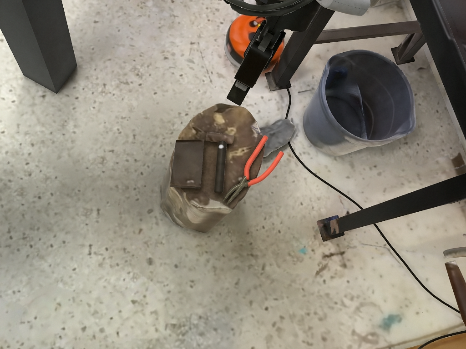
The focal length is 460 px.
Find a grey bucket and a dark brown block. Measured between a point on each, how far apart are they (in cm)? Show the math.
Grey bucket: pixel (341, 116), depth ≈ 159.9 cm
Dark brown block: pixel (182, 178), depth ≈ 100.7 cm
Offset in the image plane ≈ 53.1 cm
Depth offset = 159.9 - 100.7 = 59.2 cm
Straight-line distance = sqrt(offset in the image plane^2 + depth offset^2) = sqrt(53.1^2 + 59.2^2) = 79.5 cm
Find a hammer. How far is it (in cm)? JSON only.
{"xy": [220, 185], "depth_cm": 102.0}
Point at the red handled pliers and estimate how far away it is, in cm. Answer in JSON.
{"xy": [237, 189], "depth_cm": 103.8}
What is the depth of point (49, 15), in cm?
110.4
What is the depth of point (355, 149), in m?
1.434
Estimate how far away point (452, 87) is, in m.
0.772
